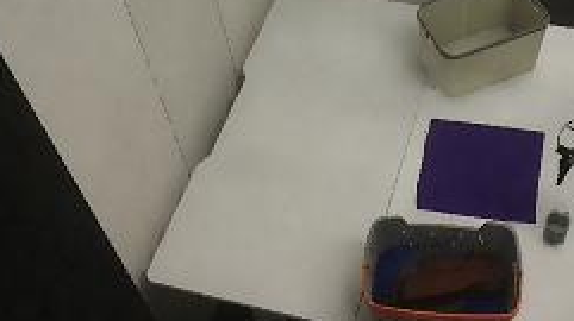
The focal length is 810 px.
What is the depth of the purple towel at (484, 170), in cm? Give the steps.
True span ≈ 33.7 cm
Endpoints: (421, 164), (540, 177)
Span in the image = √((540 - 421)² + (177 - 164)²) = 120 px
Distance from the camera = focal length × true span / span in the image = 810 × 33.7 / 120 = 227.5 cm
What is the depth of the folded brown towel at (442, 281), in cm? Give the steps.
True span ≈ 27.6 cm
Endpoints: (398, 288), (504, 272)
Span in the image = √((504 - 398)² + (288 - 272)²) = 107 px
Distance from the camera = focal length × true span / span in the image = 810 × 27.6 / 107 = 208.9 cm
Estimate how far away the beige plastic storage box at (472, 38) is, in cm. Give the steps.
True span ≈ 39.3 cm
Endpoints: (422, 56), (547, 12)
Span in the image = √((547 - 422)² + (56 - 12)²) = 133 px
Distance from the camera = focal length × true span / span in the image = 810 × 39.3 / 133 = 239.3 cm
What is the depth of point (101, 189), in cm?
197.8
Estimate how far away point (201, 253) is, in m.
2.260
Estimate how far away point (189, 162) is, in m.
2.471
